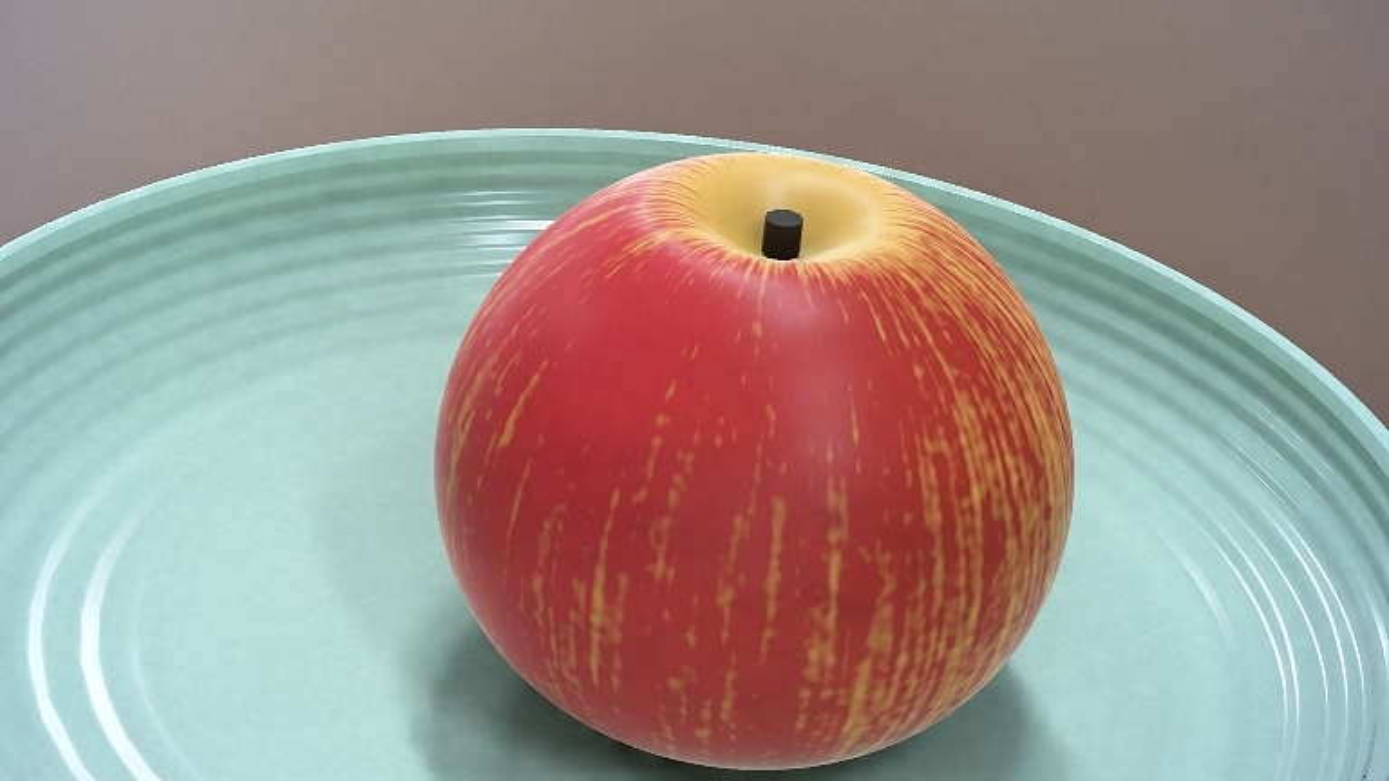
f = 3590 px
- is the apple @ (854,378) thinner than 40 millimeters across
- No.
